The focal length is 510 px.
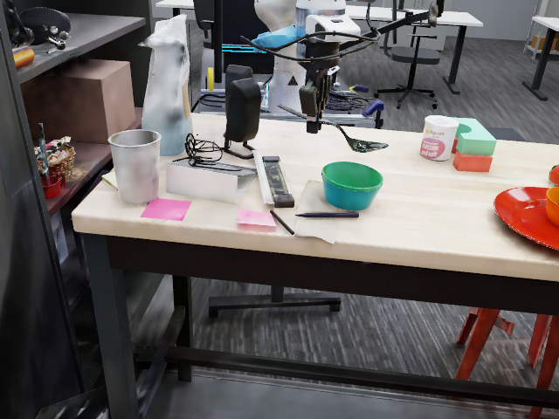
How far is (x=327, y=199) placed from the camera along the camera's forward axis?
98.7 cm

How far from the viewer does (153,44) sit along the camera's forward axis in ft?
3.31

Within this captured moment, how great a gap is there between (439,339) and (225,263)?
1.48 m

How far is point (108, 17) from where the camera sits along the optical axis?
1.89 meters

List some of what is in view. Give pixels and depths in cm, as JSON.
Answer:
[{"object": "red plate", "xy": [526, 216], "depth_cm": 98.5}, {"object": "black spoon", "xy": [355, 142], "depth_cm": 98.6}, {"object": "stool", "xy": [484, 325], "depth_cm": 168.6}, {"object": "black speaker", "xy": [246, 92], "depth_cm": 108.8}, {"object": "pink note", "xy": [174, 210], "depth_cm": 93.3}]

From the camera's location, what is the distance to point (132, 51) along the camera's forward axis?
78.42 inches

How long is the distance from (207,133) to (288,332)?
1.11 metres

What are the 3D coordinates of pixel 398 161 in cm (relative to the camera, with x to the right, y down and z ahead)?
(28.3, -11.5, 120.1)

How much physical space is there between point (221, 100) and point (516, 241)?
1157 mm

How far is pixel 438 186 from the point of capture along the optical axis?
1.09 metres

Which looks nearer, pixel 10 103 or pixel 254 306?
pixel 10 103

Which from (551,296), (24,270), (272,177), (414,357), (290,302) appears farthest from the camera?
(290,302)

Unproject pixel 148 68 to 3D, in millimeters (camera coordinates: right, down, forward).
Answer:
(-525, -563, 2019)

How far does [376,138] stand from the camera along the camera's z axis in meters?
1.32

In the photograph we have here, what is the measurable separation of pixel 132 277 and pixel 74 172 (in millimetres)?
823

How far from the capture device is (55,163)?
141.8 centimetres

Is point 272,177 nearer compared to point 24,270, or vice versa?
point 272,177

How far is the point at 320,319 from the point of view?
219.1 cm
